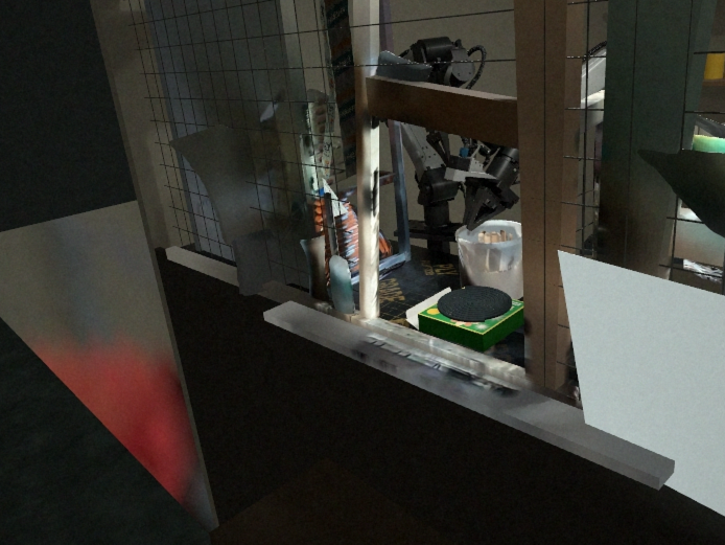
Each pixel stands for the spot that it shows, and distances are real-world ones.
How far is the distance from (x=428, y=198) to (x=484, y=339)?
577 millimetres

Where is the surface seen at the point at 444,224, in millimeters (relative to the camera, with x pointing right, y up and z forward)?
(200, 117, 1526)

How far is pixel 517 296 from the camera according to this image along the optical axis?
3.782 ft

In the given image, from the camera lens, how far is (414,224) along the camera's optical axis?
1591mm

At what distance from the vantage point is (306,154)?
1145 mm

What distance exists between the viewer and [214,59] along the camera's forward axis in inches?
50.34

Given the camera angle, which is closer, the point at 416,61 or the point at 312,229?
the point at 312,229

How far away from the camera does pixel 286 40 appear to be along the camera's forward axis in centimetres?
108.1

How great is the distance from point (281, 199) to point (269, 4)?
1.197ft

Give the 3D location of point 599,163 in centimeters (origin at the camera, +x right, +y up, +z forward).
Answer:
(39.7, 18.2, 104.5)

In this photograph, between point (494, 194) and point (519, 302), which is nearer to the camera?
point (519, 302)

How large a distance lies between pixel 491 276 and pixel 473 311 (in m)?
0.108

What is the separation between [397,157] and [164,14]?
0.607 meters

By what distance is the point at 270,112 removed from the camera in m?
1.197

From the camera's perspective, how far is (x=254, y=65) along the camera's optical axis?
1.185 metres

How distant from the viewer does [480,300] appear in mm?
1081
